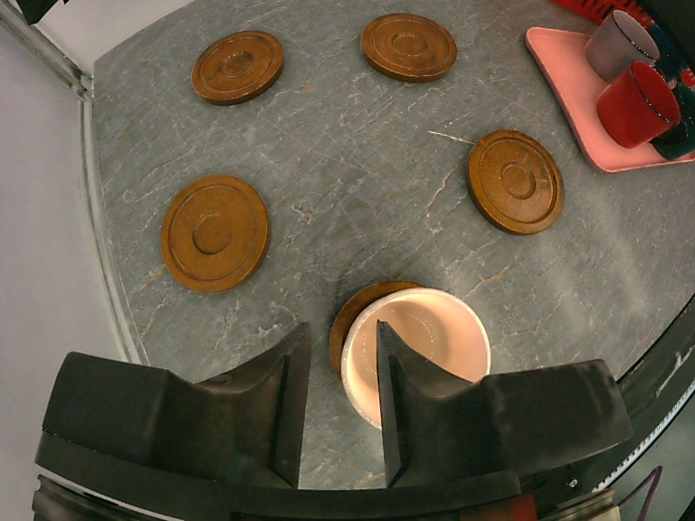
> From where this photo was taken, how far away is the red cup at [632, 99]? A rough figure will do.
around 23cm
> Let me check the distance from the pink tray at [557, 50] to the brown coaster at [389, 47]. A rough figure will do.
around 25cm
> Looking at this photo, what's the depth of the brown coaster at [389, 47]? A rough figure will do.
around 30cm
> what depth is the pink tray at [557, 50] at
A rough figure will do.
around 31cm
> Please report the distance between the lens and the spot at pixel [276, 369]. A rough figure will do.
around 9cm
